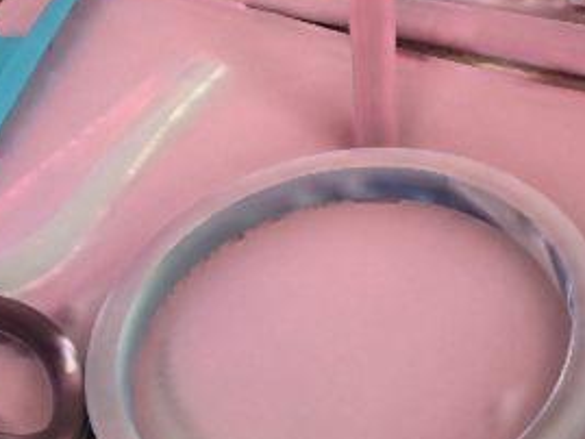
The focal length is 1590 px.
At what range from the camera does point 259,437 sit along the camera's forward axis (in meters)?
0.266

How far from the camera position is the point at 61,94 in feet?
1.104

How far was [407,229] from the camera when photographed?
0.293m

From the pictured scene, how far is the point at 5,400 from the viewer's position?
0.281m

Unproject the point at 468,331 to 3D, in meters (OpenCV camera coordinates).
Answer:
(0.030, 0.019, 0.274)

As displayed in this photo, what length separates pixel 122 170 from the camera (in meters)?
0.316

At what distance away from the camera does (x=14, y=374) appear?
0.936ft

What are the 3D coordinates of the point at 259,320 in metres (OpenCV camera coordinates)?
(-0.006, 0.018, 0.284)

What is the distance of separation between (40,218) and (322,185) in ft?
0.188

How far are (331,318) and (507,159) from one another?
48 mm

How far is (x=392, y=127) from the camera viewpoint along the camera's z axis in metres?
0.301

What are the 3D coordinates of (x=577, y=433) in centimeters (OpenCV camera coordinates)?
(4.4, 3.3, 24.6)

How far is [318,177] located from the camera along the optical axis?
0.295m

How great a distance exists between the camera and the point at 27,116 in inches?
13.14
